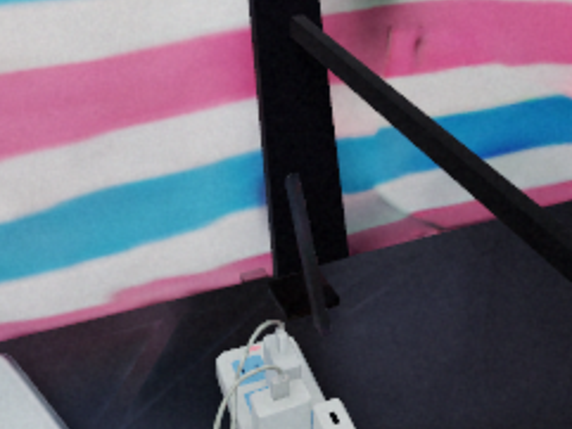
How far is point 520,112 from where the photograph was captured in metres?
0.930

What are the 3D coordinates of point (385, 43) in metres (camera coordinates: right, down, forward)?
(0.116, -0.191, 0.793)

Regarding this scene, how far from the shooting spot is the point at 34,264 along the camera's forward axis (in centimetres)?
73.4

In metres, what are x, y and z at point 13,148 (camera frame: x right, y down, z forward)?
(-0.209, -0.056, 0.656)

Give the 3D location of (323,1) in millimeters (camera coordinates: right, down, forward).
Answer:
(45, -219, 742)

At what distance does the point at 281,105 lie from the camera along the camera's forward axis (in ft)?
2.351

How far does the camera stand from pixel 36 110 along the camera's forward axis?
64.9 centimetres

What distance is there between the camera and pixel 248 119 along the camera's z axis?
75.6cm

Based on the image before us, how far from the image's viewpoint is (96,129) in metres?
0.681

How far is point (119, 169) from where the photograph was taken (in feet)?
2.345

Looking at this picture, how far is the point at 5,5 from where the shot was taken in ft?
1.943

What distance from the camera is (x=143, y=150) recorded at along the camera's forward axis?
714 millimetres
